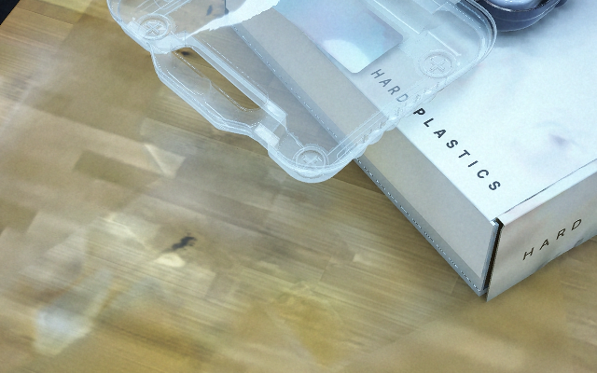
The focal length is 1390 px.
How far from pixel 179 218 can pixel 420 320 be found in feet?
0.775

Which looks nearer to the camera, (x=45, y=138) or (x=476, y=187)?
(x=476, y=187)

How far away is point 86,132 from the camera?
1.309 m

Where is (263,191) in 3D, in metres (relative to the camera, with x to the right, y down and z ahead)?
(-0.032, 0.005, 1.269)

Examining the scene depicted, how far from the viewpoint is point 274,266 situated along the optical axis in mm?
1217

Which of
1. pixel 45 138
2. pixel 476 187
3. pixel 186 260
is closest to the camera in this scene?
pixel 476 187

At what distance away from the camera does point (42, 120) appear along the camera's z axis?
1.318 m

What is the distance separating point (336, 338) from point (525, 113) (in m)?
0.251

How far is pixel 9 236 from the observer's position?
1232 mm

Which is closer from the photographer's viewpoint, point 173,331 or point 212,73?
point 173,331

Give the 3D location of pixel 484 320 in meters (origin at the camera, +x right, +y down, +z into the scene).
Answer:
(0.159, 0.114, 1.186)

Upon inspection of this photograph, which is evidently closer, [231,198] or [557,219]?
[557,219]

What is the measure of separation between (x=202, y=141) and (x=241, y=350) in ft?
0.765

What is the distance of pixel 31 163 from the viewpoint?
1285 millimetres

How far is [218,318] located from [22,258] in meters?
0.184

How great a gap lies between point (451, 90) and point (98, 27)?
0.394 meters

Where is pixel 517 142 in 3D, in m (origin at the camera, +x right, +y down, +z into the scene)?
(0.184, -0.037, 1.165)

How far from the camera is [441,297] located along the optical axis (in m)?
1.199

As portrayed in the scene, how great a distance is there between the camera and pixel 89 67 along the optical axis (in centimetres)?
136.2

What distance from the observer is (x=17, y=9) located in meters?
1.410

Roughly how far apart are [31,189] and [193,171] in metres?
0.149

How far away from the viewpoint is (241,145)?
51.31 inches

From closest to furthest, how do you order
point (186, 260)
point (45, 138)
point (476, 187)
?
point (476, 187) → point (186, 260) → point (45, 138)
